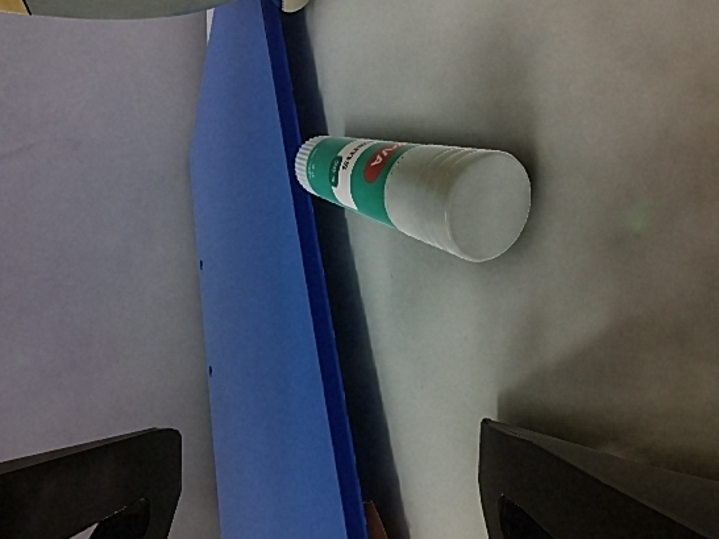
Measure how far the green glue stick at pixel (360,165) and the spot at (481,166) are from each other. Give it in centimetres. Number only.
3.5
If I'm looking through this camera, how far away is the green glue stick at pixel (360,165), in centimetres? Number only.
10.0
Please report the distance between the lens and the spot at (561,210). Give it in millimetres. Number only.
75
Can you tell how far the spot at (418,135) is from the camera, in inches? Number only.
4.4
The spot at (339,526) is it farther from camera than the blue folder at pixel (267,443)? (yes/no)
no
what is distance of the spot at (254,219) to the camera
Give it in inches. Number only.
7.7
